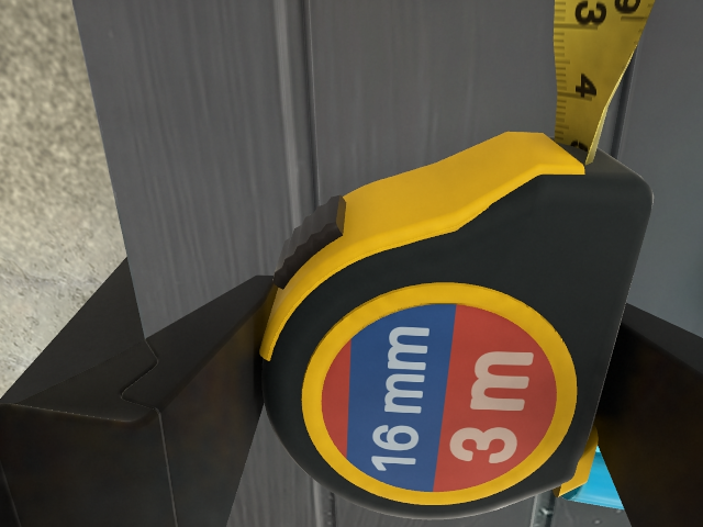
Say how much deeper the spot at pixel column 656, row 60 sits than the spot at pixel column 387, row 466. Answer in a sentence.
Depth-wise, the spot at pixel column 656, row 60 exceeds the spot at pixel column 387, row 466 by 1.9 inches.

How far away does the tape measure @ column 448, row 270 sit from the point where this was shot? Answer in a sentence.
The distance between the lens and the tape measure @ column 448, row 270 is 3.1 inches.

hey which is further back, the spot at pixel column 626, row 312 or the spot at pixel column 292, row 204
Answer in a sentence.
Of the spot at pixel column 626, row 312 and the spot at pixel column 292, row 204, the one sitting further away is the spot at pixel column 292, row 204.

